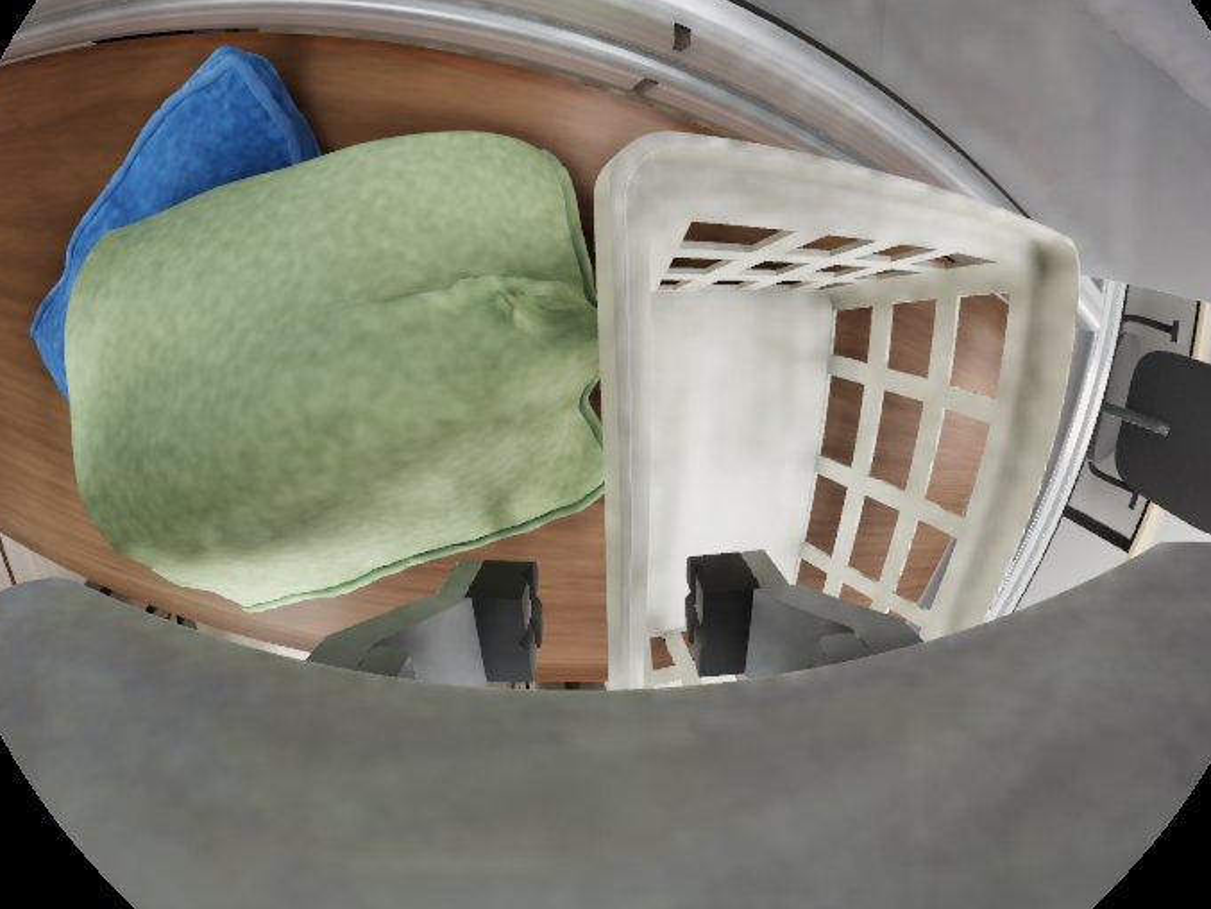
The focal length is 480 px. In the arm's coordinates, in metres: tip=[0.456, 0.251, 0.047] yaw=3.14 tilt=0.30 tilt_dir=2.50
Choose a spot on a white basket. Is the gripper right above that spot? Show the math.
White basket: at (673, 444)
Going straight down, the gripper lands at: (576, 501)
Gap right in the picture ~ 0.026 m
Gap up in the picture ~ 0.013 m
Picture right, in the arm's axes = (cos(yaw), sin(yaw)) = (cos(3.14), sin(3.14)) = (-1.000, 0.002)
Picture up, in the arm's axes = (-sin(yaw), cos(yaw)) = (-0.002, -1.000)
Move = gap right * picture right + gap up * picture up = 0.026 * (-1.000, 0.002) + 0.013 * (-0.002, -1.000) = (-0.026, -0.013) m
New position = tip + move = (0.456, 0.251) + (-0.026, -0.013) = (0.430, 0.238) m
Distance to move = sqrt((-0.026)**2 + (-0.013)**2) = 0.029 m
Lined up (within 0.02 m)? 0.029 >= 0.02, so no
